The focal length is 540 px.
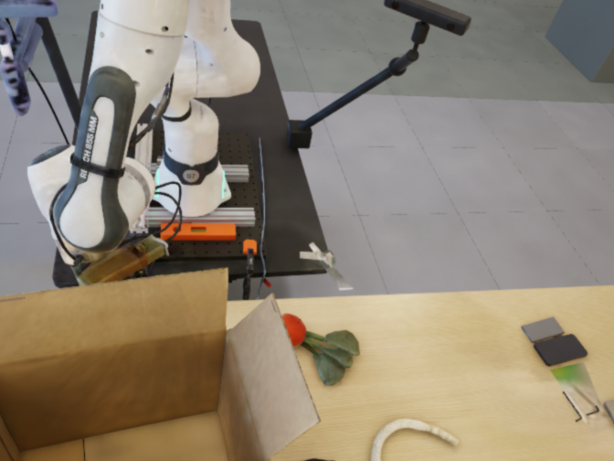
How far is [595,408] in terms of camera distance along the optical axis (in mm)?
1120

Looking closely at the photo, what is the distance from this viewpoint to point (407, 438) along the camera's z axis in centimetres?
100.7

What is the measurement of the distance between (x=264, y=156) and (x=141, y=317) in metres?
0.800

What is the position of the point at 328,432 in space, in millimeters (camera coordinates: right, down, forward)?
(39, 369, 990)

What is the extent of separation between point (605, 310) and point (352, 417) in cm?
72.6

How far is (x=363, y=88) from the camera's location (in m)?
1.320

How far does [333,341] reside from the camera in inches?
42.85

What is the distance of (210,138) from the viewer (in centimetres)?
109.5

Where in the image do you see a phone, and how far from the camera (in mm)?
(564, 353), 1192 mm

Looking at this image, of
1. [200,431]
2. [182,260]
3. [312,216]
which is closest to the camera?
[200,431]

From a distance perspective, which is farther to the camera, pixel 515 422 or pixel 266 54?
pixel 266 54

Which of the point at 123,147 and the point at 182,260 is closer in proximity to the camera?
the point at 123,147

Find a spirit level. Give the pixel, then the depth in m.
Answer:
(186, 234), 1.186 m

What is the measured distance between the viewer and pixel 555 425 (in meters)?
1.077

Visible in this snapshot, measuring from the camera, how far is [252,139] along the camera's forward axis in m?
1.510

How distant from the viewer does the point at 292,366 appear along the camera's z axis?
0.689m

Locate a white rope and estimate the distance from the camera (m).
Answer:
[387, 427], 0.999 m

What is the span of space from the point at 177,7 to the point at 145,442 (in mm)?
696

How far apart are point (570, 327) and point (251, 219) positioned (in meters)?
0.785

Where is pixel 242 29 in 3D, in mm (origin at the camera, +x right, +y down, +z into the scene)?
(-235, -731, 1948)
